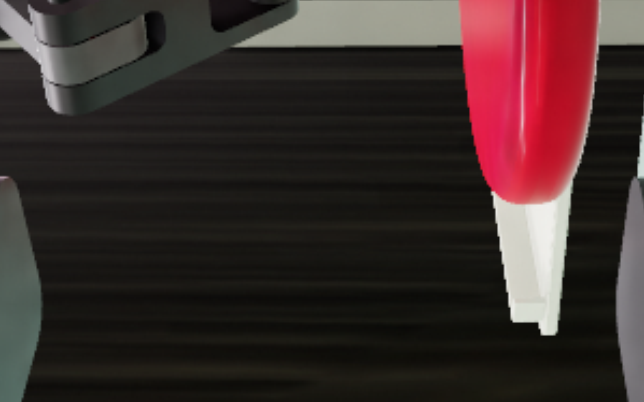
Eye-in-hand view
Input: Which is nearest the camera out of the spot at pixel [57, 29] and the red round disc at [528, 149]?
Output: red round disc at [528, 149]
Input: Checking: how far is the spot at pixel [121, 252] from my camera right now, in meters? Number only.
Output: 1.033
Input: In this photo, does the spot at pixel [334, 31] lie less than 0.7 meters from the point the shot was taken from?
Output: no
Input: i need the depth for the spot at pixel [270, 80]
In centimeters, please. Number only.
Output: 126.2
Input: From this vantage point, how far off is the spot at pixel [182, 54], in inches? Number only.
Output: 11.5
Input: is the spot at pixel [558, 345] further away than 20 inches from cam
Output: yes
